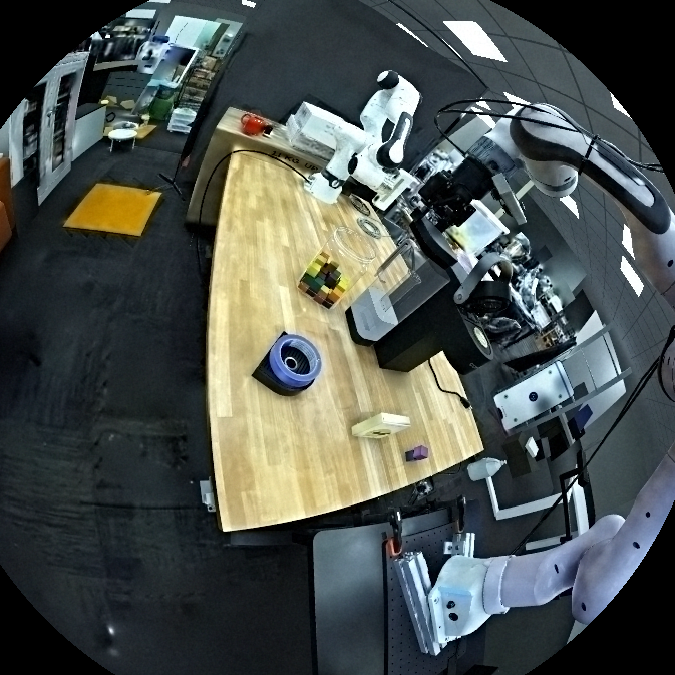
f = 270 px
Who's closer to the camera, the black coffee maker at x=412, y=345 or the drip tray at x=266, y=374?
drip tray
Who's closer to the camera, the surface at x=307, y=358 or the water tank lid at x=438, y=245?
water tank lid at x=438, y=245
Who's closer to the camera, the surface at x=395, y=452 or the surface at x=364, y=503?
surface at x=395, y=452
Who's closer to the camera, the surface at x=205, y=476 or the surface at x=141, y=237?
surface at x=205, y=476
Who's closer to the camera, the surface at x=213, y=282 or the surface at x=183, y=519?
surface at x=213, y=282
